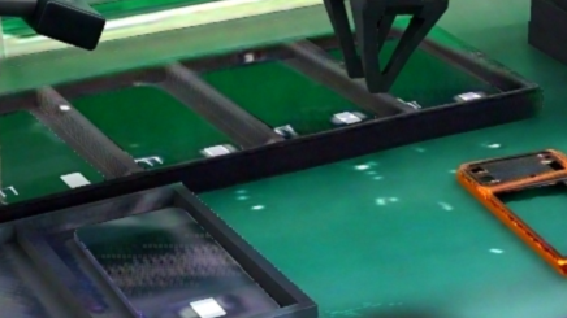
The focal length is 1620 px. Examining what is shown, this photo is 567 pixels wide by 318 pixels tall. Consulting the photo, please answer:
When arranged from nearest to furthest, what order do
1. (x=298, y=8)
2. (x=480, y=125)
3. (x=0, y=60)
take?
(x=480, y=125), (x=0, y=60), (x=298, y=8)

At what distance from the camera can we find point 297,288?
919mm

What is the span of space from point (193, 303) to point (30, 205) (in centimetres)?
17.3

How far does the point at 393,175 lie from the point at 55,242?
9.62 inches

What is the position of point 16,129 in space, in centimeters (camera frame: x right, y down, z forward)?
(-19.5, -2.2, 117.9)

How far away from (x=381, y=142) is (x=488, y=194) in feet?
0.380

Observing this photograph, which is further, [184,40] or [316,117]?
[184,40]

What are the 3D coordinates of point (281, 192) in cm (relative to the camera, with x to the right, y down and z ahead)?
(-0.1, 2.3, 109.4)

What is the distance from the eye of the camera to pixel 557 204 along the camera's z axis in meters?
1.062

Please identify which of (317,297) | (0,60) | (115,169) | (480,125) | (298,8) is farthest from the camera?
(298,8)

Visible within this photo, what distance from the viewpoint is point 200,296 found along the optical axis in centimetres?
92.3

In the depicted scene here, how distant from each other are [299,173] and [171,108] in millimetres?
135

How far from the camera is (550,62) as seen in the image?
1.310 meters

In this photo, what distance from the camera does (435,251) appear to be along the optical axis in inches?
39.57

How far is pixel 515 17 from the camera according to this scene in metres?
1.420

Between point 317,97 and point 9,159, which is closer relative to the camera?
point 9,159

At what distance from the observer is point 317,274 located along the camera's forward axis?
981mm

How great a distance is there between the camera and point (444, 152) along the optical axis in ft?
3.767

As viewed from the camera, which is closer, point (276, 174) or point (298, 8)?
point (276, 174)

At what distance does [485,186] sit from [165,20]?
0.441 metres

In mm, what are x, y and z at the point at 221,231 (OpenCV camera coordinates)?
(-38, 45, 991)

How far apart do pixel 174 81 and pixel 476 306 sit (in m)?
0.413

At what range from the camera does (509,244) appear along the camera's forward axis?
101.0 cm
